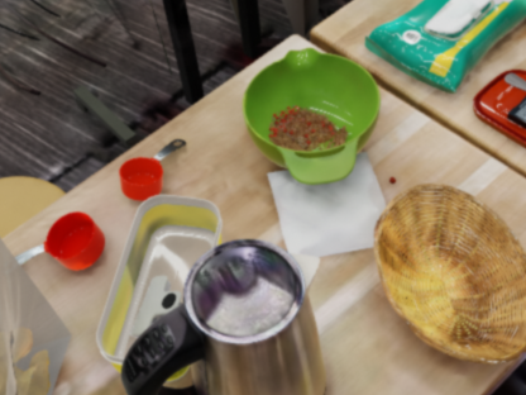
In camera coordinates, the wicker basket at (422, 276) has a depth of 94.0 centimetres.
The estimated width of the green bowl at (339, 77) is 19.1 centimetres.
